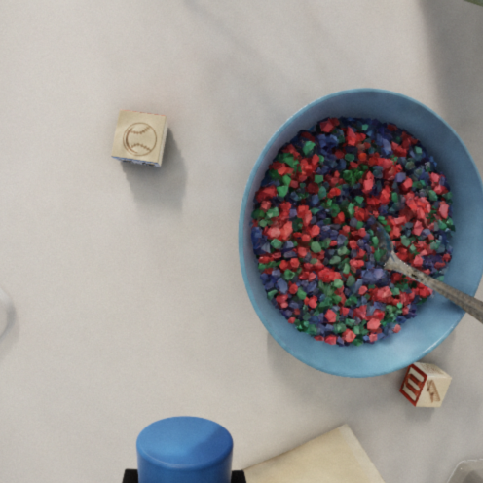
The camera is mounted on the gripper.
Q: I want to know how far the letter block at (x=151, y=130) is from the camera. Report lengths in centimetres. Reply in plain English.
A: In camera coordinates, the letter block at (x=151, y=130) has a depth of 22.1 cm.
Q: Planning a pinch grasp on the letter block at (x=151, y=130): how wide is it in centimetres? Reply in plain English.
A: To fit around the letter block at (x=151, y=130), the fingers should spread 3.1 cm.
